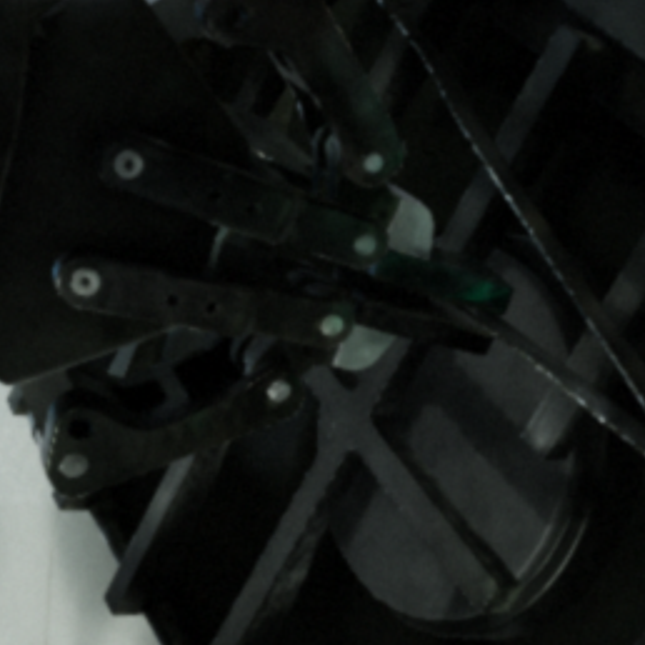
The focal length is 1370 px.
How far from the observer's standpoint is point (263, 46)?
0.275 m

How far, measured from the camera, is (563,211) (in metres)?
0.408

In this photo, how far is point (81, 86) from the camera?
0.879ft

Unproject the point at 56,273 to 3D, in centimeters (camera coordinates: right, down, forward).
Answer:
(-5.3, -1.0, 27.7)

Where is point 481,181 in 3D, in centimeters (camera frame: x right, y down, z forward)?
(4.2, -3.7, 36.0)

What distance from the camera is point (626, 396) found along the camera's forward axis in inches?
14.59

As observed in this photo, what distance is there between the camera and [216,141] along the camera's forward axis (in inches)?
11.12

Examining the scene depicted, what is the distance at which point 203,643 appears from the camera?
0.480 meters

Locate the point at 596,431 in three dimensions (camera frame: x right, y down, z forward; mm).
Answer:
(74, 29, 367)

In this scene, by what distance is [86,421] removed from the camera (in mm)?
300

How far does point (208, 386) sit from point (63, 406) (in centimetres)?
4.0

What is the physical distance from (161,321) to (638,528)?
158 mm

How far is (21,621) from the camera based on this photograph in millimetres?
601

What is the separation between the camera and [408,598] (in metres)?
0.406
